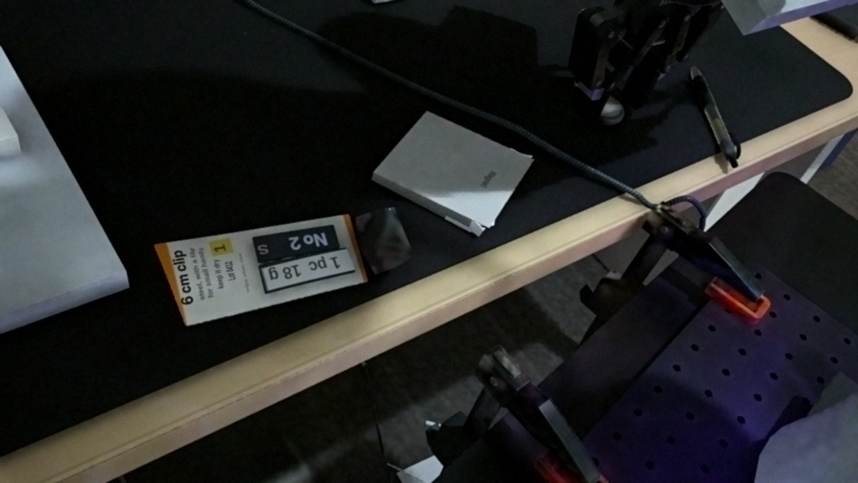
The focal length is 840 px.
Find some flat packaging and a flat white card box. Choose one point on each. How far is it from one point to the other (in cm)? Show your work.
Flat packaging: pixel (314, 266), depth: about 51.3 cm
Flat white card box: pixel (475, 198), depth: about 57.8 cm
Gap across the image: about 11.2 cm
Depth gap = 57.8 - 51.3 = 6.5 cm
Straight-line distance = sqrt(gap across the image^2 + depth gap^2) = sqrt(11.2^2 + 6.5^2) = 12.9 cm
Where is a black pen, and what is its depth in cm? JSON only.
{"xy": [709, 109], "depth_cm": 71.3}
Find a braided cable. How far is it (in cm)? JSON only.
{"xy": [376, 68], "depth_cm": 66.0}
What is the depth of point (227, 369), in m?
0.47
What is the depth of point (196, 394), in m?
0.45
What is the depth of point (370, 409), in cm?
132.4
